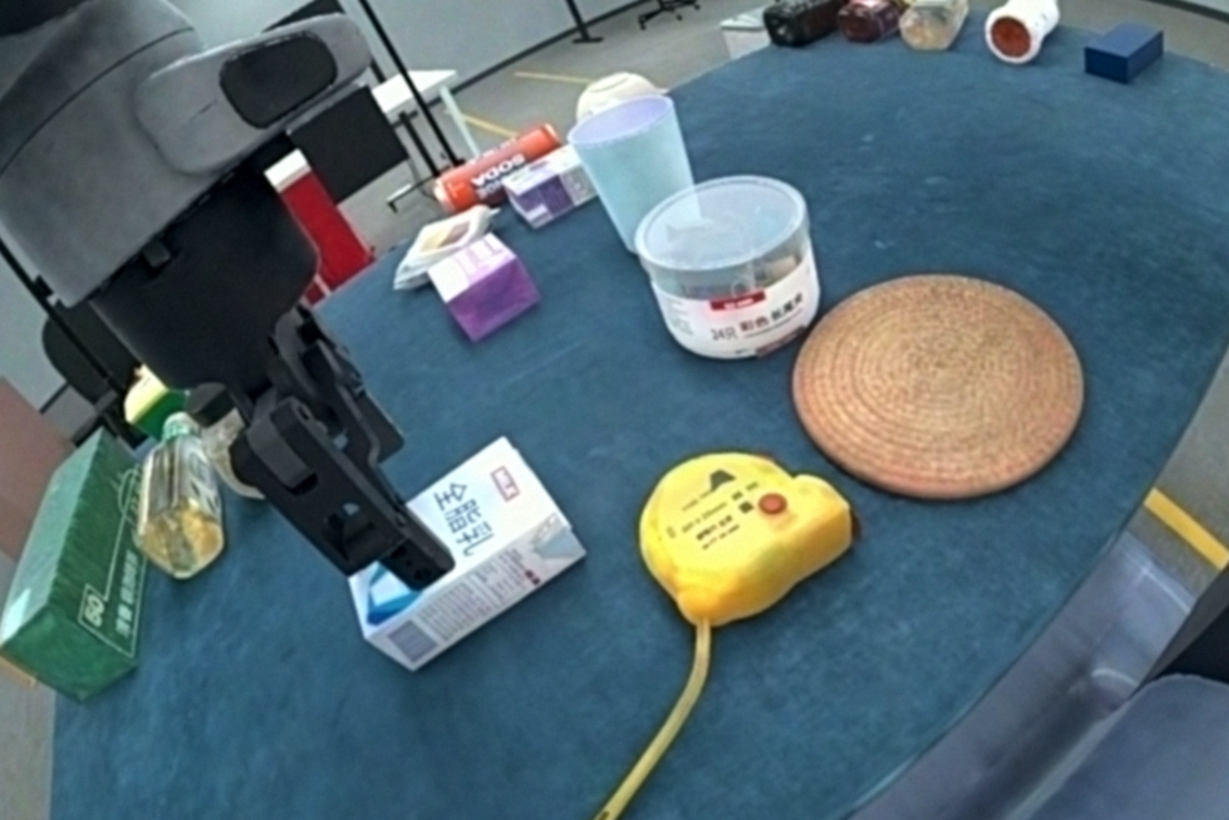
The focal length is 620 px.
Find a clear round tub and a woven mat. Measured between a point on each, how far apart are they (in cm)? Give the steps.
Clear round tub: pixel (766, 315), depth ≈ 32.0 cm
Woven mat: pixel (897, 418), depth ≈ 26.4 cm
Offset in the image plane ≈ 7.4 cm
Depth offset = 32.0 - 26.4 = 5.6 cm
Total distance = √(offset in the image plane² + depth offset²) = √(7.4² + 5.6²) = 9.3 cm
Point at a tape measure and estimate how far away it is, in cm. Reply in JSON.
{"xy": [724, 533], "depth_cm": 22.9}
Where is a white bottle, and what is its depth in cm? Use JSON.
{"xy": [1025, 23], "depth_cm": 43.5}
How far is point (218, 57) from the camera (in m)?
0.126
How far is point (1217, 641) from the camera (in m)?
0.257
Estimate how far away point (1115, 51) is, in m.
0.374
